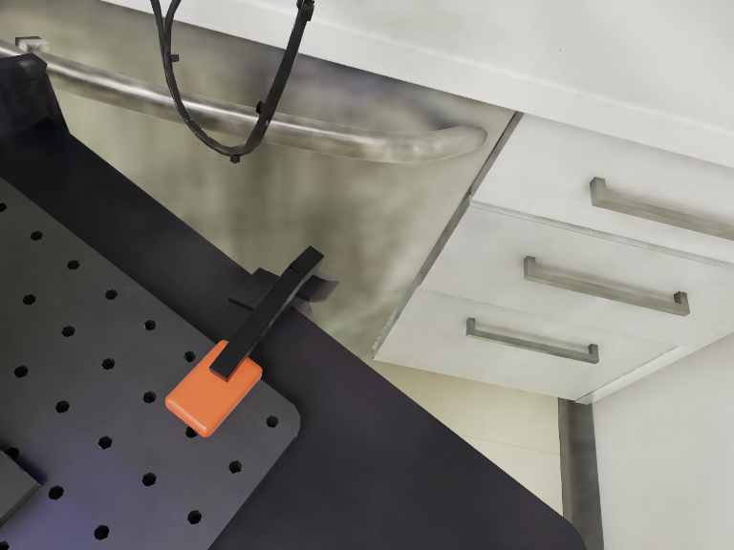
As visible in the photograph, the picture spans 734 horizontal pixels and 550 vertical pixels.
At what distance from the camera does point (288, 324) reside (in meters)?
0.301

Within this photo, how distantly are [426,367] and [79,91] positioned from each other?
0.836 m

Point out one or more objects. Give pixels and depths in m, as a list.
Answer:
- drawer (641, 296): 0.741 m

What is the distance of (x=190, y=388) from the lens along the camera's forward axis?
0.820 feet

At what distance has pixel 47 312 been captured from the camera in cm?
26.0

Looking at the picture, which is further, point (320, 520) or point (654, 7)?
point (654, 7)

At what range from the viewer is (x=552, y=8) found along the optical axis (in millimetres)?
540

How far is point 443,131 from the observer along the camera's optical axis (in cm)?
53.6

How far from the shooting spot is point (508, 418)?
1.256m

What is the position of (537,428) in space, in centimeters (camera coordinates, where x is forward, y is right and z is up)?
(125.9, 39.0, -35.1)

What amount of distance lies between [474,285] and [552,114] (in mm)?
348

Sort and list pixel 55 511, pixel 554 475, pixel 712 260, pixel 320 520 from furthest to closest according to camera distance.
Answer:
1. pixel 554 475
2. pixel 712 260
3. pixel 320 520
4. pixel 55 511

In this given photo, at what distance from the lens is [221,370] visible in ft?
0.821

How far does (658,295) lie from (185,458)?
0.726 m

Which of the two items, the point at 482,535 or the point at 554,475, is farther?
the point at 554,475

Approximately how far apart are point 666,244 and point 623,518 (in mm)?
586

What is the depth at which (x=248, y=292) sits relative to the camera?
29.9cm

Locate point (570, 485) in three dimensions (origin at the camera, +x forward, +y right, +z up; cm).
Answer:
(119.4, 44.1, -45.7)
